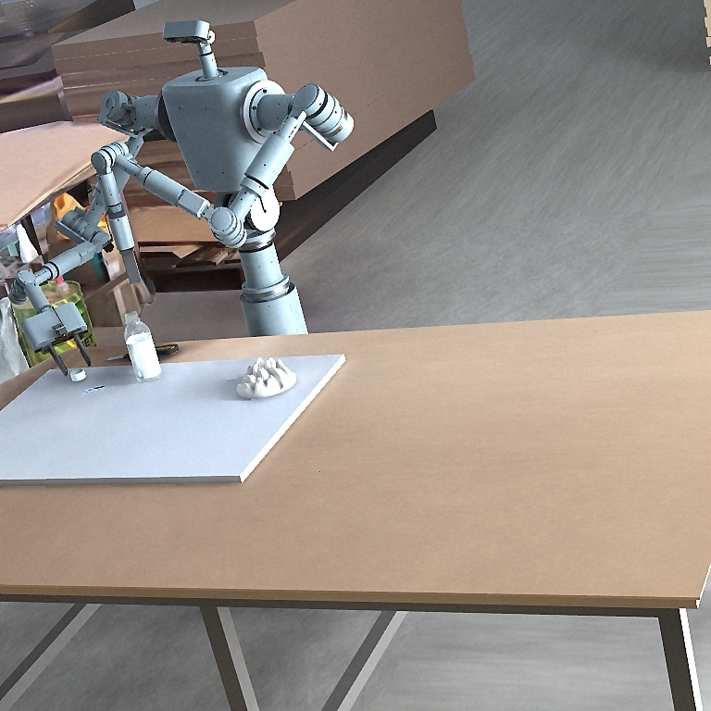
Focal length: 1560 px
Say whether the clear plastic bottle @ (143, 342) is located less than 7 meters from the camera that shot this. Write 1 for yes and 0 for no. Answer: 1
How far does the spot at pixel (589, 604) lie from the point of view of this shot, in metres? Answer: 2.74
Does the camera see the spot at pixel (499, 562) from a shorter distance than the crumpled rag @ (265, 380)? Write 1 for yes and 0 for no. Answer: 1
the spot at pixel (474, 580) further than 1 meter from cam
Write 1 for yes and 0 for no. Answer: 1
What's the range from the camera to the spot at pixel (49, 439), in metres? Answer: 3.86
The spot at pixel (376, 623) and the crumpled rag @ (265, 380): distance, in metres? Answer: 0.67
